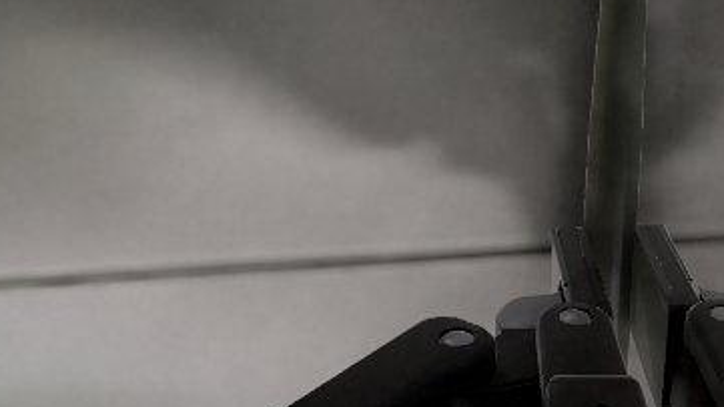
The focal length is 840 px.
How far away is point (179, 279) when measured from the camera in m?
0.20

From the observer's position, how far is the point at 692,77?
16.6cm

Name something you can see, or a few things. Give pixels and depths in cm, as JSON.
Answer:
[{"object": "grey combination wrench", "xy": [618, 215], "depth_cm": 16.0}]

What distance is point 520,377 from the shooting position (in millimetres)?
123

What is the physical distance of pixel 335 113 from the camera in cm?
18.0

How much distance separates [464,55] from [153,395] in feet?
0.36

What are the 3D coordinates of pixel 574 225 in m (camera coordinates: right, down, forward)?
(0.047, 0.005, 0.182)

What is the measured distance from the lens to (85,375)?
0.21 meters

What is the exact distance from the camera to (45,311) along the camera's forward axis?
20.6 centimetres

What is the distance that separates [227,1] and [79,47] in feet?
0.11

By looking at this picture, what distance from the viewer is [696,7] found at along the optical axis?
0.529ft

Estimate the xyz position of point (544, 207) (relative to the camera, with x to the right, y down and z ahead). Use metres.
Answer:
(0.040, 0.001, 0.181)

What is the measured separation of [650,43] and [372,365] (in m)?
0.09

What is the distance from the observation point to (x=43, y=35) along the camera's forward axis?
18.2 cm
